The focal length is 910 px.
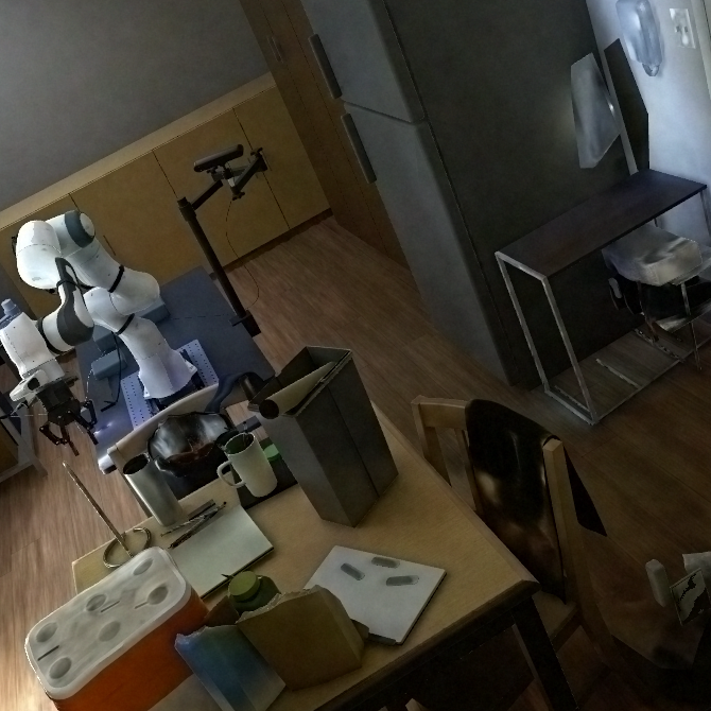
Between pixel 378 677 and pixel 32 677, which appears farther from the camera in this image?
pixel 32 677

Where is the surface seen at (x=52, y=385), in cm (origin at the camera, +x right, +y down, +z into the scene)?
(-70.0, 7.0, 208.7)

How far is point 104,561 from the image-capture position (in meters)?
2.31

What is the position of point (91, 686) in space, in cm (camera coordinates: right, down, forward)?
(-45.9, 57.5, 157.0)

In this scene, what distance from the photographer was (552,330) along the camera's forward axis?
348.5cm

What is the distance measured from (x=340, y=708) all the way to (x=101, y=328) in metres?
2.20

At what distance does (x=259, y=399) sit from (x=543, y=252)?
1463 millimetres

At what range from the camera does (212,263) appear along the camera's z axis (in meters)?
3.10

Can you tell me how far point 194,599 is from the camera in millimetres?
1656

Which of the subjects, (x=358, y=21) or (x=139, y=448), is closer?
(x=139, y=448)

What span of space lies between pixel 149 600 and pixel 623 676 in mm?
1207

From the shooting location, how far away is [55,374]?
2.09 meters

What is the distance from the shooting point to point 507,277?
3267mm

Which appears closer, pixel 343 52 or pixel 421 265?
pixel 343 52

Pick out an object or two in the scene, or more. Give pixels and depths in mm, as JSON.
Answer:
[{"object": "metal loop stand", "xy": [122, 541], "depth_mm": 2303}, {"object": "side table", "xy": [542, 245], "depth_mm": 3133}, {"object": "gray tall bin", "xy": [311, 441], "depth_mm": 1926}, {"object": "brown paper bag", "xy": [310, 652], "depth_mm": 1683}]

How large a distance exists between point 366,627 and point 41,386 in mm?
930

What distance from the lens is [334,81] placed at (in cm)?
348.7

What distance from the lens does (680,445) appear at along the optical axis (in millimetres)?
3004
